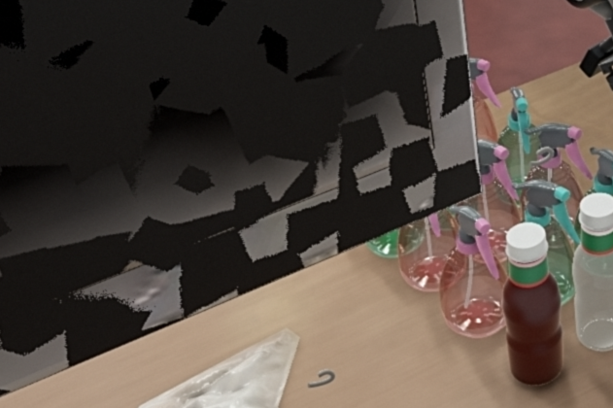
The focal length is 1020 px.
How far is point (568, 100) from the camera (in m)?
1.619
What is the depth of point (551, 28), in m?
3.187
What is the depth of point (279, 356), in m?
1.246
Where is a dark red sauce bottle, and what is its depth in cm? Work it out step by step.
Location: (541, 361)
Edges: (506, 323), (560, 316)
Size in pixels = √((560 − 506)² + (323 − 316)²) = 54 px
True size ≈ 6.1 cm
Distance from the camera = focal length × true size / size in pixels = 1020 × 6.1 / 54 = 115.2 cm
